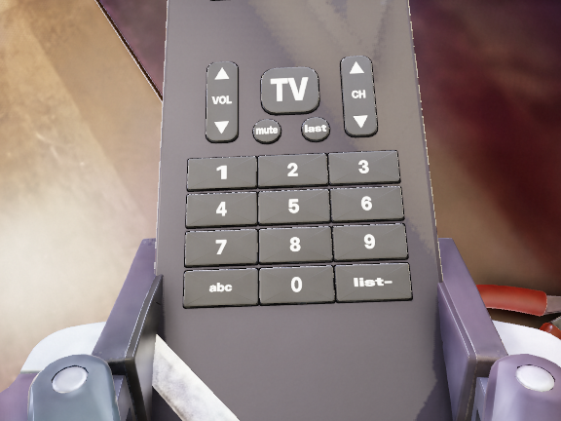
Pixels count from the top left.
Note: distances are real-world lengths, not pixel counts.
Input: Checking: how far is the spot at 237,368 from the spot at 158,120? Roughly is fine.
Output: 21 cm
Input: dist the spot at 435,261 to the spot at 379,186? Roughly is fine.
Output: 2 cm
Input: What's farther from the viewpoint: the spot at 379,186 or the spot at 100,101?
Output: the spot at 100,101
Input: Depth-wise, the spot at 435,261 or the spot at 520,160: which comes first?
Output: the spot at 435,261
